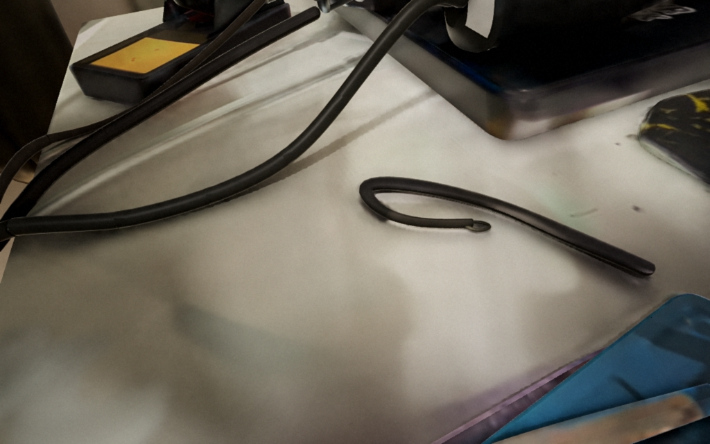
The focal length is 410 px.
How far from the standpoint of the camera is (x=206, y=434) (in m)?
0.109

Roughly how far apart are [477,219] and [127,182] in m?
0.166

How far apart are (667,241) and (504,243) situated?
0.057 metres

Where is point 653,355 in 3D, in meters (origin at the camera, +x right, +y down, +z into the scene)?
(0.080, 0.036, 0.109)

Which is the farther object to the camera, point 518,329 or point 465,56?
point 465,56

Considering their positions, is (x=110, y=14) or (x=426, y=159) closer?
(x=426, y=159)

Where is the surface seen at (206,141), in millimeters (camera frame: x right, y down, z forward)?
(-81, -44, 222)

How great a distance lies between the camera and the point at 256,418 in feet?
0.366

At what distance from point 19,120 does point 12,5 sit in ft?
0.276

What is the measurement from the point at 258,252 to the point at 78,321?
0.065m

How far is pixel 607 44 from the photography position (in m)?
0.210

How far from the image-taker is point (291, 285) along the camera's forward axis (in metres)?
0.144

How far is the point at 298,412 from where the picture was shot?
0.367ft

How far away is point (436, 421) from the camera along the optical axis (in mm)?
107

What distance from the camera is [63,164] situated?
0.593 ft

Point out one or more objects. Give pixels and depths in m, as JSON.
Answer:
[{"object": "black cord", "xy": [272, 162], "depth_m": 0.181}, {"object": "purple cloth", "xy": [460, 436], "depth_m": 0.099}]

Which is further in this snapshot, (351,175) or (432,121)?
(432,121)

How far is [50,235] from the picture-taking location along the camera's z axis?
0.573ft
